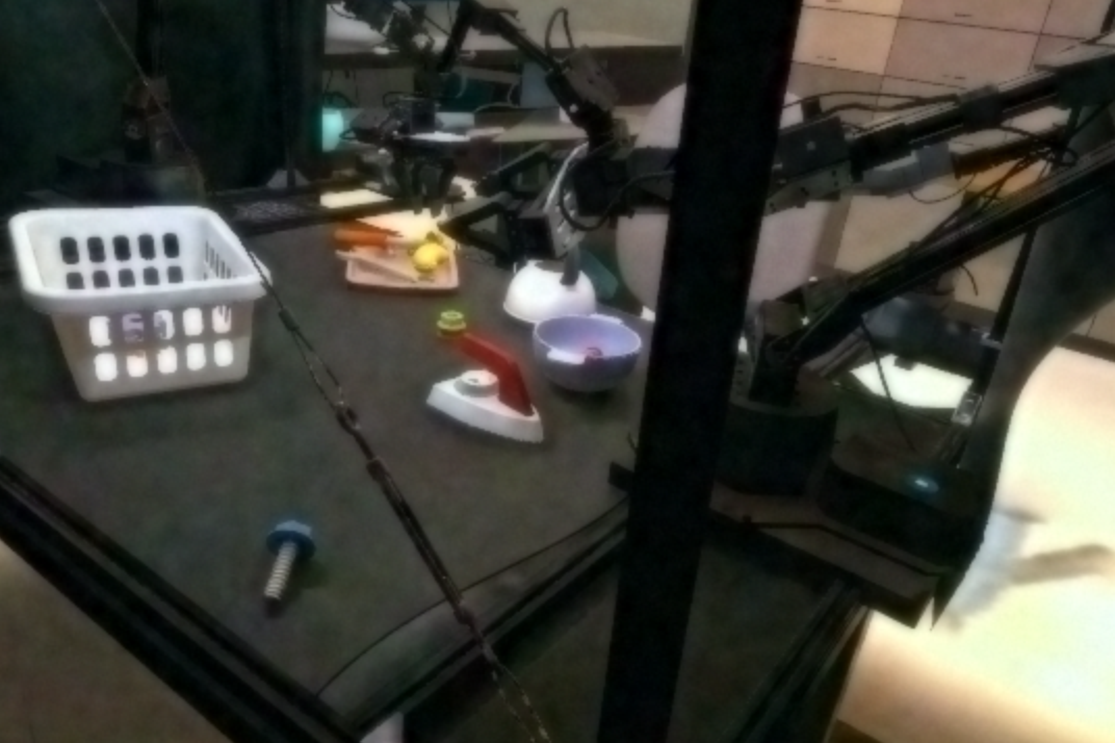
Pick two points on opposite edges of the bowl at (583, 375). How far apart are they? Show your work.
Actual size ≈ 10.9 cm
Opposite edges: (534, 352), (638, 352)
Size in pixels = 638 - 534 = 104 px
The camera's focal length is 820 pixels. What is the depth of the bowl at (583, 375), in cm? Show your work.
Distance from the camera = focal length × actual size / size in pixels = 820 × 10.9 / 104 = 85.9 cm
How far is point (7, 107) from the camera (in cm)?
114.1
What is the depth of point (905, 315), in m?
1.085
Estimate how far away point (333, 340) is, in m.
0.943
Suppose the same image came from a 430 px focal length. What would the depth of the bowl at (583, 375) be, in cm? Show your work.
Distance from the camera = focal length × actual size / size in pixels = 430 × 10.9 / 104 = 45.1 cm
